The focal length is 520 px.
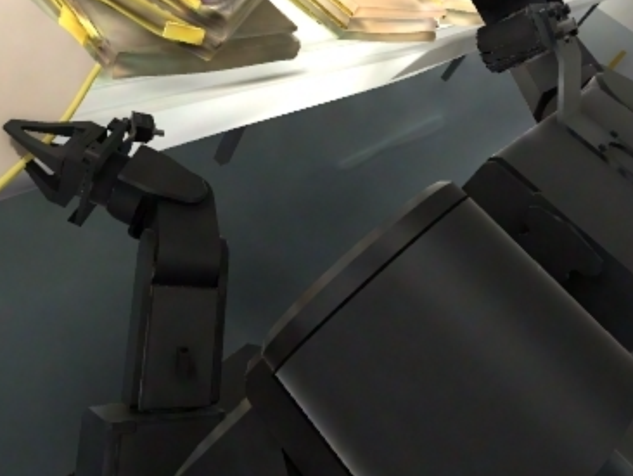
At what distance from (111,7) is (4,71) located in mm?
237

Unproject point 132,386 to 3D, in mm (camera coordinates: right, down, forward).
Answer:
(-152, 121, 445)

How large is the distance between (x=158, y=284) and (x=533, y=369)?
0.362 m

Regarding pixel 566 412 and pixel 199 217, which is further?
pixel 199 217

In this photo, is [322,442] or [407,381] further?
[322,442]

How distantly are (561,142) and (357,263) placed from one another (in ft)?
0.641

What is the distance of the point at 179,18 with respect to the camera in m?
0.681

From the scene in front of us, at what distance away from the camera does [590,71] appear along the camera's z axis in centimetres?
52.7

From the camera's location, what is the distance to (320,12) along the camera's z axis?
1139 mm

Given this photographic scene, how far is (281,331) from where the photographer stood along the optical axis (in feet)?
0.688

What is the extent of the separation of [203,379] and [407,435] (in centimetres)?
31.0

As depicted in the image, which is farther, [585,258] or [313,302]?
[585,258]

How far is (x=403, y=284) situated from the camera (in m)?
0.192

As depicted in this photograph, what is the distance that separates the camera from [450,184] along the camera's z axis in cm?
22.5

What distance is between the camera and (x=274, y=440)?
0.270 metres

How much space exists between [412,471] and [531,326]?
0.065 metres

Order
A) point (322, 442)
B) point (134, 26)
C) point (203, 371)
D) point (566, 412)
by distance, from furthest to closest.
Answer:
point (134, 26)
point (203, 371)
point (322, 442)
point (566, 412)

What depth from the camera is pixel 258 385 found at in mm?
257

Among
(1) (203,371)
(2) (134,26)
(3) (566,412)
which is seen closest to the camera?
(3) (566,412)

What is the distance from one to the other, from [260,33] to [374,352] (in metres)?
0.805

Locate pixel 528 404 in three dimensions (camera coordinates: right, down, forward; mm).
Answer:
(69, 53, 183)

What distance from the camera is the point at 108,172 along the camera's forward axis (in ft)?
1.590

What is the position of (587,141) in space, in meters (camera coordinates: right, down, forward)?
(0.171, -0.062, 0.333)
